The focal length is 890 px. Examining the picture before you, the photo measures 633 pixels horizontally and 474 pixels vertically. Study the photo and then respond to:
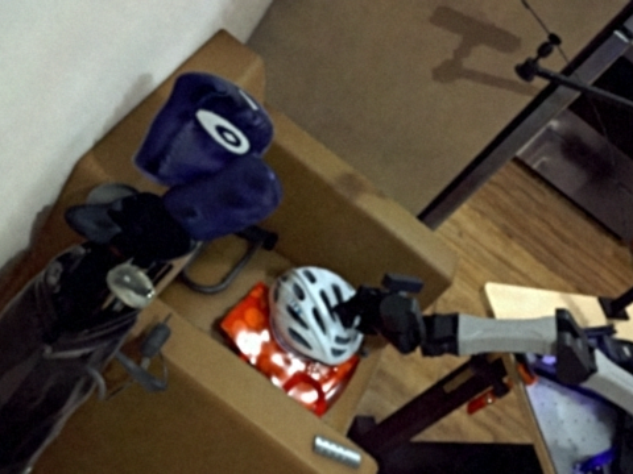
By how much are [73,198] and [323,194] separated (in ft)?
2.22

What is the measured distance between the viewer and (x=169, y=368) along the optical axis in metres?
1.50

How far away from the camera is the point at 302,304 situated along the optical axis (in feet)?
6.14

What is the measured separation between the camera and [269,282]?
2.05 meters

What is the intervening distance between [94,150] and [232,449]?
1.866ft

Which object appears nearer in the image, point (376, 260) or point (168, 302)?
point (168, 302)

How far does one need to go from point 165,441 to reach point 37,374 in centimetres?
32.5

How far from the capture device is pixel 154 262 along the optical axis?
1.38 meters

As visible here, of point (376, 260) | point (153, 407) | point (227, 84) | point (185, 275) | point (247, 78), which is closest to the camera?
point (227, 84)

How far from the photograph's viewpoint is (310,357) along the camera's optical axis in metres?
1.88

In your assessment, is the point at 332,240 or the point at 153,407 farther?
the point at 332,240

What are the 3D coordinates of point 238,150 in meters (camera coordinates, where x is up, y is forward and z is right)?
(0.131, 1.348, -0.119)

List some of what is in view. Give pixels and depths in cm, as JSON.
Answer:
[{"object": "golf clubs", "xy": [181, 142], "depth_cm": 132.8}, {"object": "dark u-shaped bar", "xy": [251, 233], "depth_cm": 209.9}, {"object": "small flat strip", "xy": [343, 452], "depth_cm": 156.0}, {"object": "white helmet", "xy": [317, 295], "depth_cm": 188.3}]

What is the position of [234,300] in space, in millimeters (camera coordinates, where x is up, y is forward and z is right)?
(-141, 1956, -181)

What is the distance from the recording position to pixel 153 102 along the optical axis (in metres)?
1.62

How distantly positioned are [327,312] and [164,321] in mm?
469

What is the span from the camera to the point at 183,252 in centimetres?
138.0

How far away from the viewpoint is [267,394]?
5.104ft
